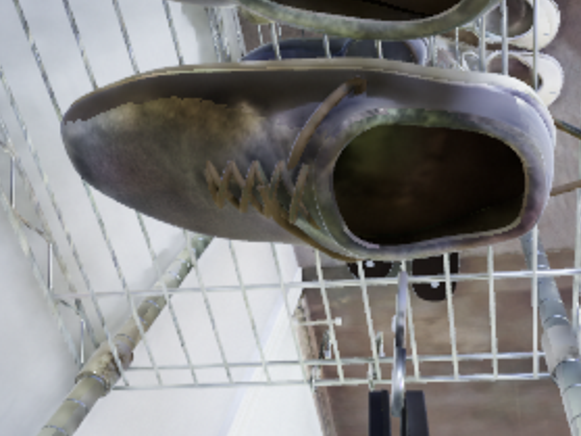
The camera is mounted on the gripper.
the spot at pixel (100, 370) depth beyond the brown shoe near (338, 178):
171 millimeters
depth to the spot at pixel (46, 1):
518 millimeters
deeper of the spot at pixel (280, 318) and the spot at pixel (402, 326):
the spot at pixel (280, 318)
